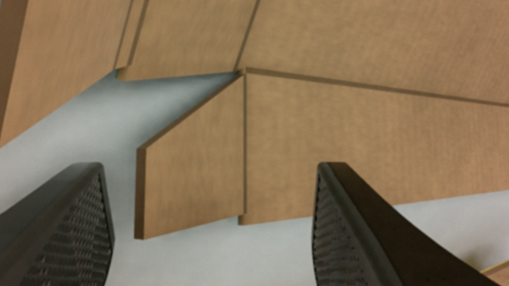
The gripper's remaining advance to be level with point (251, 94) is 4 cm.
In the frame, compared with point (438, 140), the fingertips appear lower.
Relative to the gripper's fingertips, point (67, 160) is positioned 4 cm to the left, 0 cm up and 2 cm forward.
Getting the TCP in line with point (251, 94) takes 1 cm to the right and 1 cm up.
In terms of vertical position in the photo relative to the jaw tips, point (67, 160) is further up.
